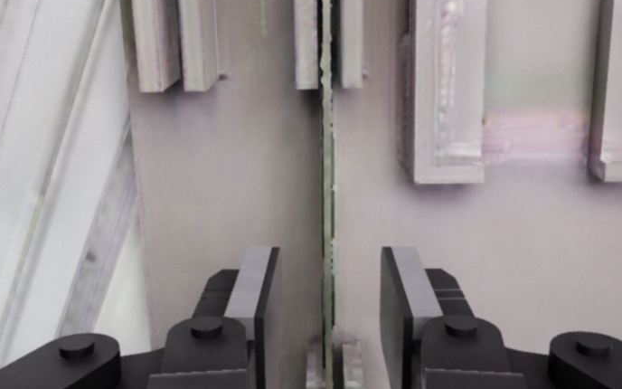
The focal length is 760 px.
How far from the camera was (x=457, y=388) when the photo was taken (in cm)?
9.0

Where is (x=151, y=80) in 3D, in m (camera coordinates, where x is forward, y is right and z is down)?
(0.172, -0.036, -0.026)

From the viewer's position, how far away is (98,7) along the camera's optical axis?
200 millimetres

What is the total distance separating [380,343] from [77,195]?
96 mm

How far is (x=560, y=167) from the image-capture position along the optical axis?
0.201 m

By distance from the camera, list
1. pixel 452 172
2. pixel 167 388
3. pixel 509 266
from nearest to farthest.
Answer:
pixel 167 388 < pixel 452 172 < pixel 509 266

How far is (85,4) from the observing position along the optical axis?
19.9 centimetres

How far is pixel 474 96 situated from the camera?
7.36 inches

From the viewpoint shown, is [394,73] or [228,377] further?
[394,73]

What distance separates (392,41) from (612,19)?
0.174 ft

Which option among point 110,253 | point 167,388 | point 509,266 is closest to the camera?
point 167,388

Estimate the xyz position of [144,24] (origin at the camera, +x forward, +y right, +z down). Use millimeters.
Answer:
(168, -37, -38)

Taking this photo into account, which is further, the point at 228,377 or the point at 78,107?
the point at 78,107

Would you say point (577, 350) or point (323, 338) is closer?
point (577, 350)

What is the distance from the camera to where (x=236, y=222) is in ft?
0.679

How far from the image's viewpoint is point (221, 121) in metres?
0.199

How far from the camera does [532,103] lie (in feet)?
0.645

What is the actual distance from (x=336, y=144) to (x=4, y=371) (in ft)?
0.372

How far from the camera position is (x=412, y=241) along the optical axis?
0.208 meters

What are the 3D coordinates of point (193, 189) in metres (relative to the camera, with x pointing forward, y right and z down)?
(0.205, -0.032, -0.001)

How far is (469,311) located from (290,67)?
0.288ft

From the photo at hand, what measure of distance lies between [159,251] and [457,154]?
0.279 ft
